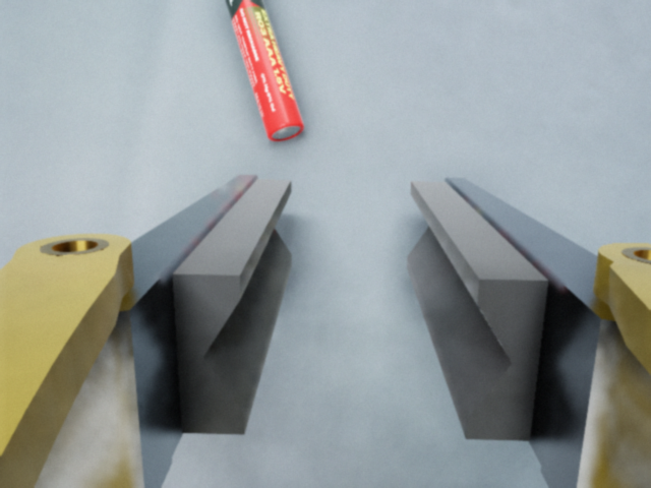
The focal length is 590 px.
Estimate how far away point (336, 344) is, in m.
0.153
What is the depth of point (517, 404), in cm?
6.8
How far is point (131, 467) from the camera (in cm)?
5.6
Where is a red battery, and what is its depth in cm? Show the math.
Position in the image: (255, 27)
Endpoints: (247, 72), (282, 61)
Span in pixels = √((282 − 247)² + (72 − 61)²) = 37 px
Real span ≈ 1.0 cm
Distance from the camera = focal length × real span / span in pixels = 590 × 1.0 / 37 = 15.9 cm
